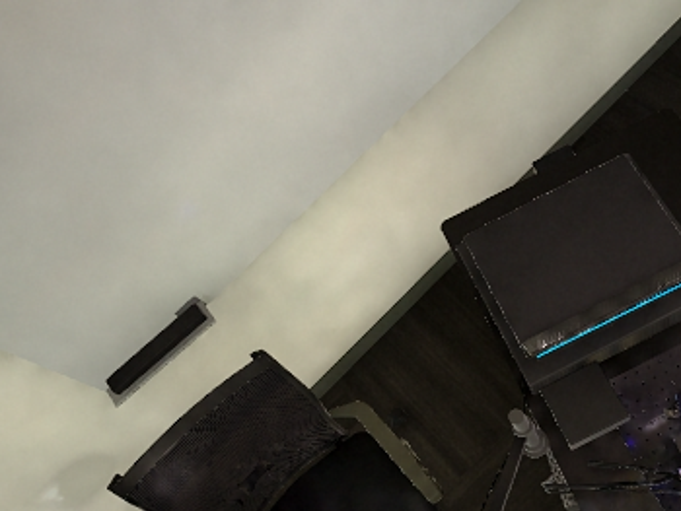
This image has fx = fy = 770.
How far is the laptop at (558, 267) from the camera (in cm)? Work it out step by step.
Physical size: about 37.1 cm
Edges: (496, 300), (665, 212)
Size in pixels = sqrt((665 - 496)^2 + (300 - 212)^2) = 191 px
Distance from the camera = focal length * physical size / size in pixels = 770 * 37.1 / 191 = 149.6 cm
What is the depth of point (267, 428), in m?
1.817
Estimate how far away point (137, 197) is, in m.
1.500
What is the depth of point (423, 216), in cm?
234.1
